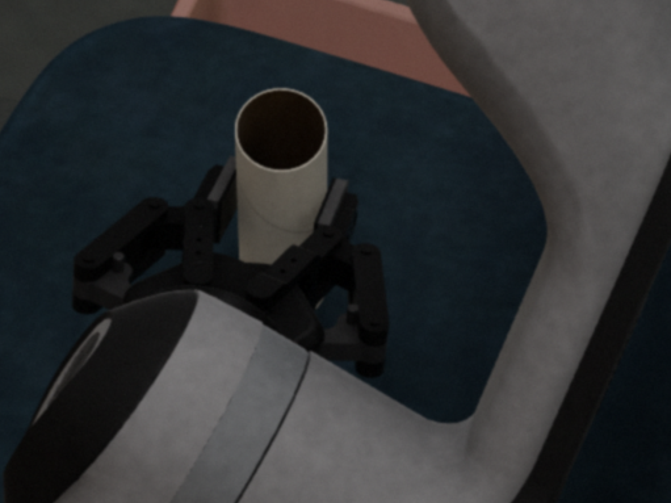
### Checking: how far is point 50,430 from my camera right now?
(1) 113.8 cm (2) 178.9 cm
(1)

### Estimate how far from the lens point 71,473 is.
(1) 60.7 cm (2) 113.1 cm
(2)

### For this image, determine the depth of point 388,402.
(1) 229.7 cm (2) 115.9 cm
(2)

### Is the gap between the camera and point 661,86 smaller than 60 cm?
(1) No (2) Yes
(1)

